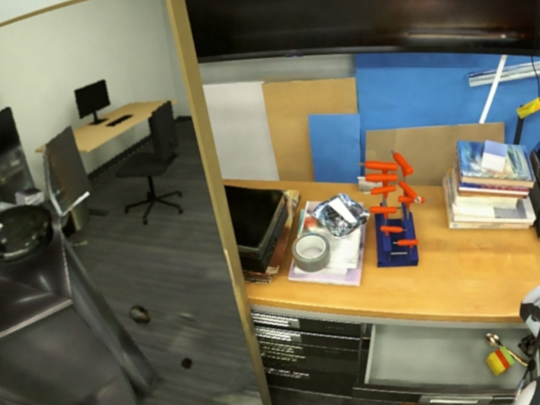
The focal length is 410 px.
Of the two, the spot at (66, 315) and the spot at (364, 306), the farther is the spot at (66, 315).
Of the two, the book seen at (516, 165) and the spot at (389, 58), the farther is the spot at (389, 58).
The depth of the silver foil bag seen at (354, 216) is 1174 mm.
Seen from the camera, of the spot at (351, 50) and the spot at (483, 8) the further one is the spot at (351, 50).
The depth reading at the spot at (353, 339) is 1179 mm.
